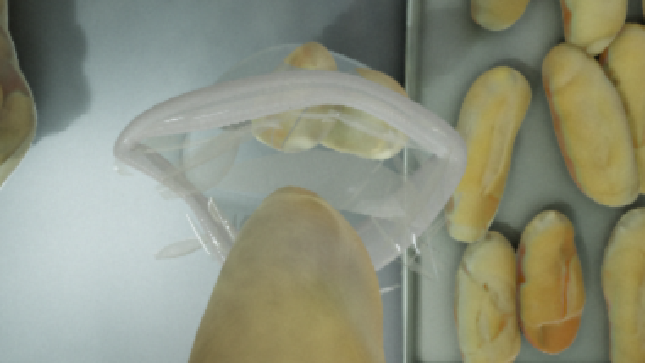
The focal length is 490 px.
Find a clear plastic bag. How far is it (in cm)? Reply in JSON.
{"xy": [425, 173], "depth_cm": 25.0}
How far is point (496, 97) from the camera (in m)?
0.397
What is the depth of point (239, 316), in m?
0.073
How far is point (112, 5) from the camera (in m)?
0.422
